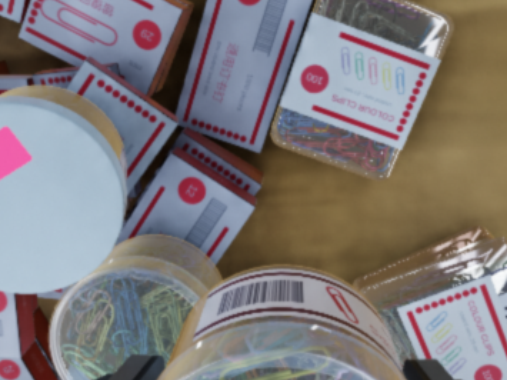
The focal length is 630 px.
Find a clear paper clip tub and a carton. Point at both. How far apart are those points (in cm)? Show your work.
Clear paper clip tub: pixel (306, 303), depth ≈ 13.2 cm
Carton: pixel (139, 137), depth ≈ 22.7 cm
Offset in the image plane ≈ 7.2 cm
Depth offset = 22.7 − 13.2 = 9.5 cm
Straight-line distance = √(offset in the image plane² + depth offset²) = √(7.2² + 9.5²) = 11.9 cm
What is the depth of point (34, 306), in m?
0.256
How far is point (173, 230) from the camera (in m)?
0.245
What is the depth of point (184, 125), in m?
0.261
